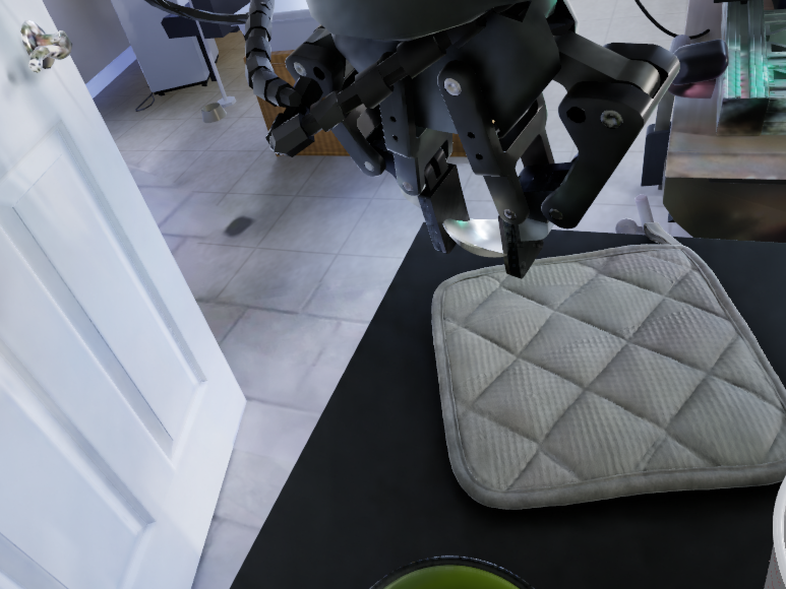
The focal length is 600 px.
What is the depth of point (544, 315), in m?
0.445
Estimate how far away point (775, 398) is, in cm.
36.1
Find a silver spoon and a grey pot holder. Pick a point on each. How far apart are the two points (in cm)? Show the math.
Silver spoon: pixel (469, 235), depth ≈ 27.6 cm
Grey pot holder: pixel (545, 381), depth ≈ 40.0 cm
Offset across the image ≈ 11.0 cm
Depth offset = 40.0 − 27.6 = 12.4 cm
Distance = √(offset across the image² + depth offset²) = √(11.0² + 12.4²) = 16.6 cm
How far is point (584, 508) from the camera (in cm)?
35.1
